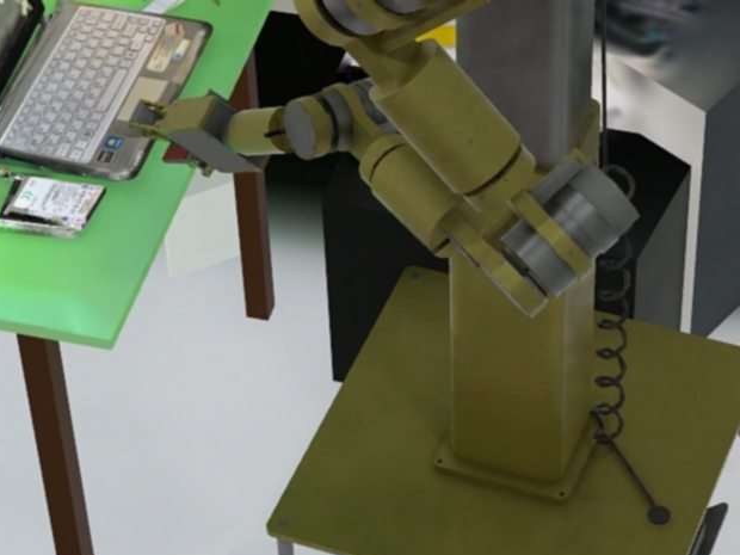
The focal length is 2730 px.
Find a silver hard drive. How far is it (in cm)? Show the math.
Position in the image: (56, 216)
Opposite edges: (4, 202), (93, 214)
Apparent size = √((93 - 4)² + (214 - 202)²) = 90 px
Real size ≈ 10.7 cm
Depth = focal length × real size / apparent size = 2730 × 10.7 / 90 = 324.6 cm
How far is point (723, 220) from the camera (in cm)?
379.9
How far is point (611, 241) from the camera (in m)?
2.595
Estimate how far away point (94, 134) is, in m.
3.173
